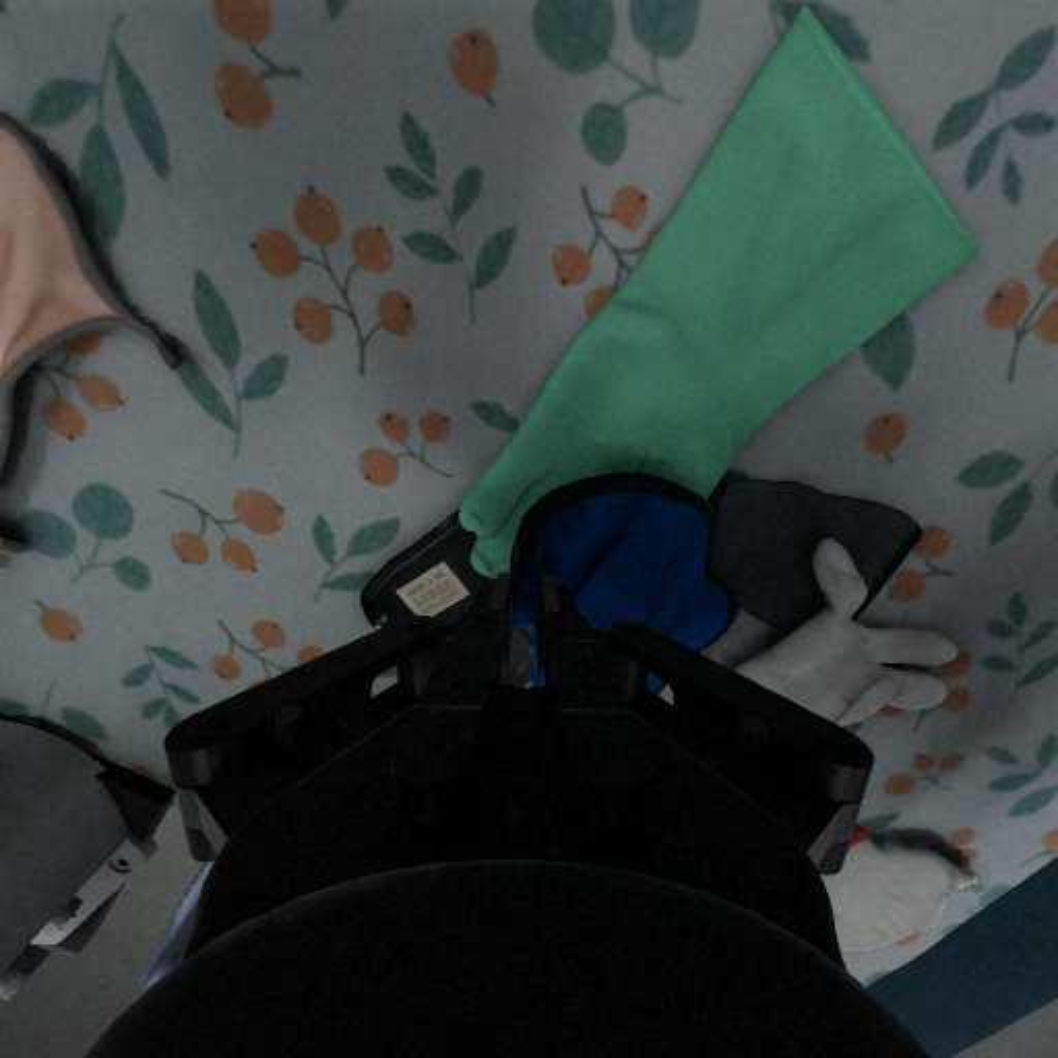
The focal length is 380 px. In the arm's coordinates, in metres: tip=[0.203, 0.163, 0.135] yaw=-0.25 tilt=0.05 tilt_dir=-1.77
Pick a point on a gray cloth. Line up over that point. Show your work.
Gray cloth: pixel (755, 521)
Where the gripper would land: (525, 551)
Error right in the image ~ 0.132 m
Error up in the image ~ 0.016 m
Image right, in the arm's axes = (cos(yaw), sin(yaw)) = (cos(-0.25), sin(-0.25)) = (0.969, -0.247)
Image up, in the arm's axes = (-sin(yaw), cos(yaw)) = (0.247, 0.969)
Move = error right * image right + error up * image up = 0.132 * (0.969, -0.247) + 0.016 * (0.247, 0.969) = (0.132, -0.017) m
New position = tip + move = (0.203, 0.163) + (0.132, -0.017) = (0.335, 0.146) m
Distance to move = sqrt(0.132**2 + (-0.017)**2) = 0.133 m
Already lined up (within 0.02 m)? 0.133 >= 0.02, so no
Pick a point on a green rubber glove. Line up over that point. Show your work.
Green rubber glove: pixel (817, 259)
Where the gripper would land: (525, 551)
Error right in the image ~ 0.135 m
Error up in the image ~ 0.146 m
Image right, in the arm's axes = (cos(yaw), sin(yaw)) = (cos(-0.25), sin(-0.25)) = (0.969, -0.247)
Image up, in the arm's axes = (-sin(yaw), cos(yaw)) = (0.247, 0.969)
Move = error right * image right + error up * image up = 0.135 * (0.969, -0.247) + 0.146 * (0.247, 0.969) = (0.167, 0.108) m
New position = tip + move = (0.203, 0.163) + (0.167, 0.108) = (0.370, 0.271) m
Distance to move = sqrt(0.167**2 + 0.108**2) = 0.199 m
Already lined up (within 0.02 m)? 0.199 >= 0.02, so no
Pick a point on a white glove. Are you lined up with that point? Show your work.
White glove: pixel (827, 664)
Where the gripper would land: (525, 551)
Error right in the image ~ 0.195 m
Error up in the image ~ -0.075 m
Image right, in the arm's axes = (cos(yaw), sin(yaw)) = (cos(-0.25), sin(-0.25)) = (0.969, -0.247)
Image up, in the arm's axes = (-sin(yaw), cos(yaw)) = (0.247, 0.969)
Move = error right * image right + error up * image up = 0.195 * (0.969, -0.247) + (-0.075) * (0.247, 0.969) = (0.170, -0.121) m
New position = tip + move = (0.203, 0.163) + (0.170, -0.121) = (0.373, 0.042) m
Distance to move = sqrt(0.170**2 + (-0.121)**2) = 0.209 m
Lined up (within 0.02 m)? 0.209 >= 0.02, so no
